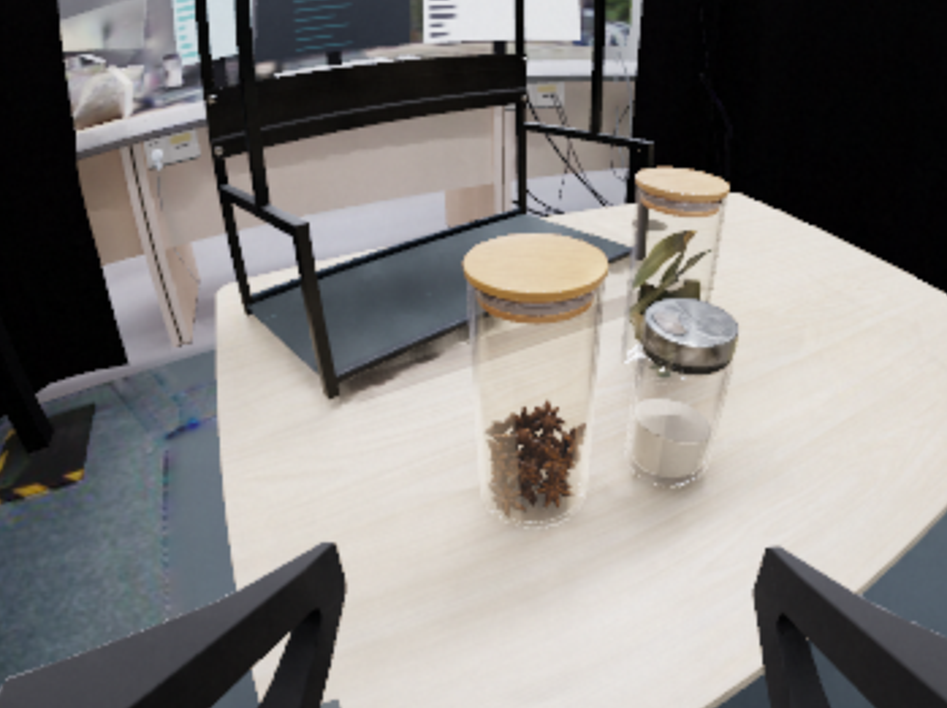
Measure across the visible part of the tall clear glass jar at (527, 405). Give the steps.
Actual span ≈ 6.0 cm
Opposite edges: (475, 405), (594, 405)
Span in pixels = 594 - 475 = 119 px
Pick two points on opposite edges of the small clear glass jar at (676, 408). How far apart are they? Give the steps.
Actual span ≈ 5.4 cm
Opposite edges: (632, 403), (721, 415)
Span in pixels = sqrt((721 - 632)^2 + (415 - 403)^2) = 90 px
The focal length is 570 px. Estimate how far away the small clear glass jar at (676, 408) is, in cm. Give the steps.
Depth = focal length * actual span / span in pixels = 570 * 5.4 / 90 = 34.2 cm
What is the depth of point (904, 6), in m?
1.04
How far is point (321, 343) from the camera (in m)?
0.39
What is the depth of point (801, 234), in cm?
75.2
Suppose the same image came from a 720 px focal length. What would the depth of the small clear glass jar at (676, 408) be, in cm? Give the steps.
Depth = focal length * actual span / span in pixels = 720 * 5.4 / 90 = 43.2 cm
